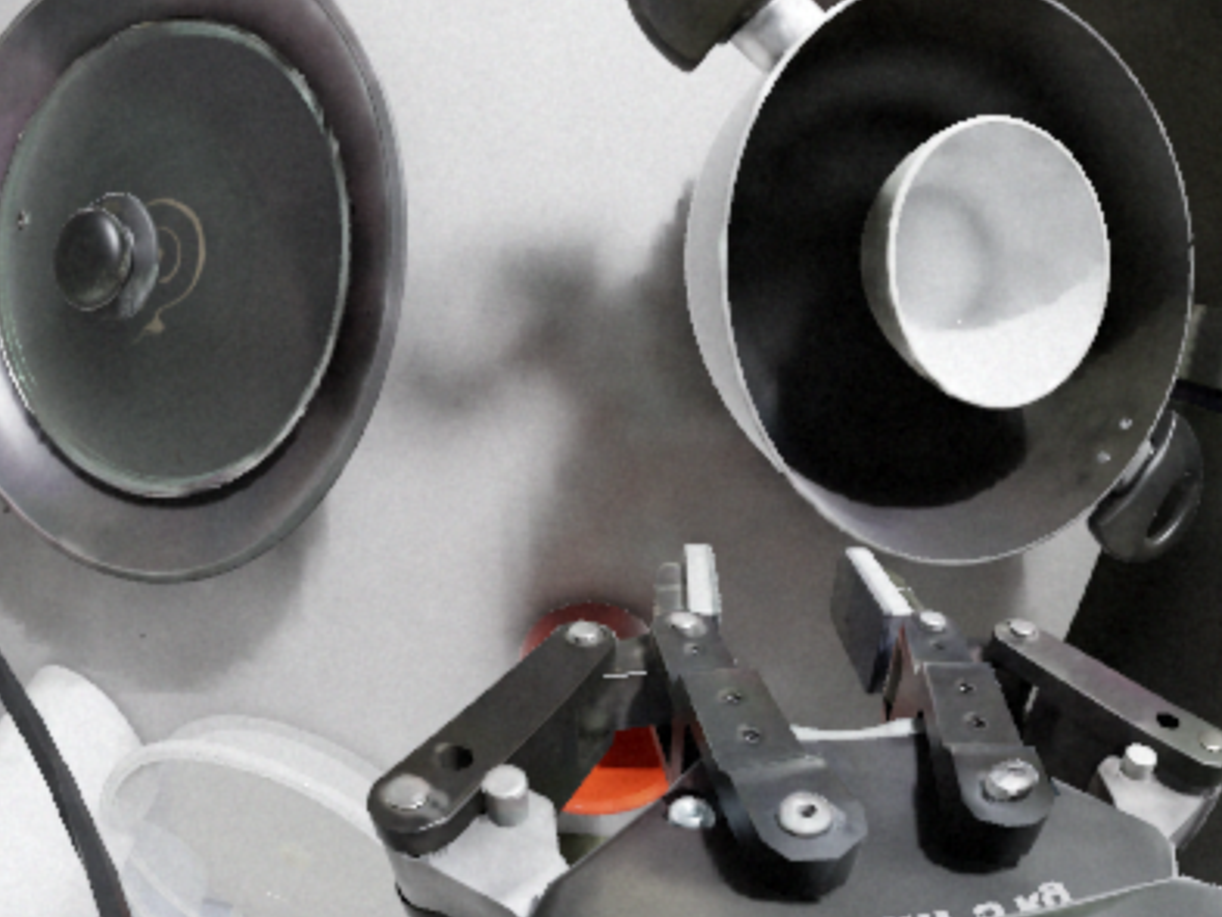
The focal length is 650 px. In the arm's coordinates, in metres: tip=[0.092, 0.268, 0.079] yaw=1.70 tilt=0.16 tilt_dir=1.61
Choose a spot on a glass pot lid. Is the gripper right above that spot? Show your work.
Glass pot lid: at (135, 219)
Going straight down, the gripper lands at: (668, 423)
Error right in the picture: about -0.258 m
Error up in the picture: about 0.099 m
Picture right, in the arm's axes = (cos(yaw), sin(yaw)) = (cos(1.70), sin(1.70)) = (-0.129, 0.992)
Picture up, in the arm's axes = (-sin(yaw), cos(yaw)) = (-0.992, -0.129)
Move = error right * picture right + error up * picture up = -0.258 * (-0.129, 0.992) + 0.099 * (-0.992, -0.129) = (-0.065, -0.269) m
Target = tip + move = (0.092, 0.268) + (-0.065, -0.269) = (0.027, -0.001) m
Length of the move = sqrt((-0.065)^2 + (-0.269)^2) = 0.277 m
Lined up (within 0.02 m)? 0.277 >= 0.02, so no
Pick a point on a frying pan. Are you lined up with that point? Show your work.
Frying pan: at (352, 101)
Going straight down, the gripper lands at: (668, 423)
Error right in the picture: about -0.156 m
Error up in the picture: about 0.150 m
Picture right, in the arm's axes = (cos(yaw), sin(yaw)) = (cos(1.70), sin(1.70)) = (-0.129, 0.992)
Picture up, in the arm's axes = (-sin(yaw), cos(yaw)) = (-0.992, -0.129)
Move = error right * picture right + error up * picture up = -0.156 * (-0.129, 0.992) + 0.150 * (-0.992, -0.129) = (-0.129, -0.174) m
Target = tip + move = (0.092, 0.268) + (-0.129, -0.174) = (-0.037, 0.094) m
Length of the move = sqrt((-0.129)^2 + (-0.174)^2) = 0.217 m
Lined up (within 0.02 m)? 0.217 >= 0.02, so no
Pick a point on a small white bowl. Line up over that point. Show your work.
Small white bowl: at (956, 231)
Going straight down, the gripper lands at: (668, 423)
Error right in the picture: about 0.150 m
Error up in the picture: about 0.110 m
Picture right, in the arm's axes = (cos(yaw), sin(yaw)) = (cos(1.70), sin(1.70)) = (-0.129, 0.992)
Picture up, in the arm's axes = (-sin(yaw), cos(yaw)) = (-0.992, -0.129)
Move = error right * picture right + error up * picture up = 0.150 * (-0.129, 0.992) + 0.110 * (-0.992, -0.129) = (-0.128, 0.135) m
Target = tip + move = (0.092, 0.268) + (-0.128, 0.135) = (-0.036, 0.403) m
Length of the move = sqrt((-0.128)^2 + 0.135^2) = 0.186 m
Lined up to begin with (within 0.02 m)? 0.186 >= 0.02, so no
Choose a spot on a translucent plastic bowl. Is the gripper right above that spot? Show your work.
Translucent plastic bowl: at (303, 760)
Going straight down, the gripper lands at: (668, 423)
Error right in the picture: about -0.210 m
Error up in the picture: about -0.200 m
Picture right, in the arm's axes = (cos(yaw), sin(yaw)) = (cos(1.70), sin(1.70)) = (-0.129, 0.992)
Picture up, in the arm's axes = (-sin(yaw), cos(yaw)) = (-0.992, -0.129)
Move = error right * picture right + error up * picture up = -0.210 * (-0.129, 0.992) + (-0.200) * (-0.992, -0.129) = (0.225, -0.183) m
Target = tip + move = (0.092, 0.268) + (0.225, -0.183) = (0.317, 0.085) m
Length of the move = sqrt(0.225^2 + (-0.183)^2) = 0.290 m
Lined up (within 0.02 m)? 0.290 >= 0.02, so no
